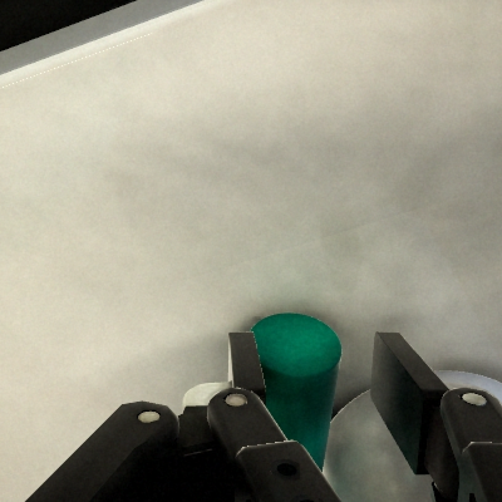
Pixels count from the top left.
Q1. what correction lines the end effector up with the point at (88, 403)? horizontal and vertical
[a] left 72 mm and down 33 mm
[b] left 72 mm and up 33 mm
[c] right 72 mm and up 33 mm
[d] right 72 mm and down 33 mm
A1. [a]

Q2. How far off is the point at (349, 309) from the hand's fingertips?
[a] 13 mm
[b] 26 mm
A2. [b]

